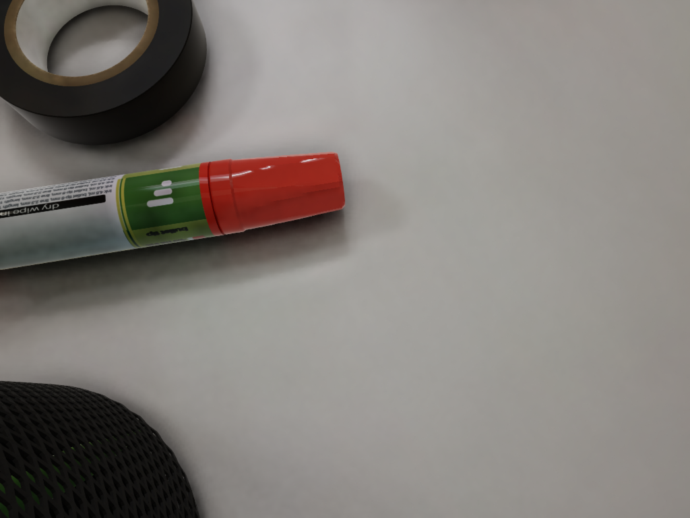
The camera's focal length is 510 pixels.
Range to the red marker near (81, 212)? No need to be exact. Answer in a sentence.

The depth is 12 centimetres.

Compute the norm of the vector from the spot at pixel (212, 249) to the red marker near (81, 212). No need to be exact. Tell me briefly.

Roughly 3 centimetres.

Report the depth value at the spot at pixel (212, 249). No need to be exact. Answer in a sentence.

That's 14 centimetres.

Distance of the spot at pixel (53, 353) from the lens? No need to be exact. Tell me briefly.

Depth: 13 centimetres.

Let me know the depth of the spot at pixel (69, 202). No need to be exact. Tell me briefly.

Approximately 12 centimetres.

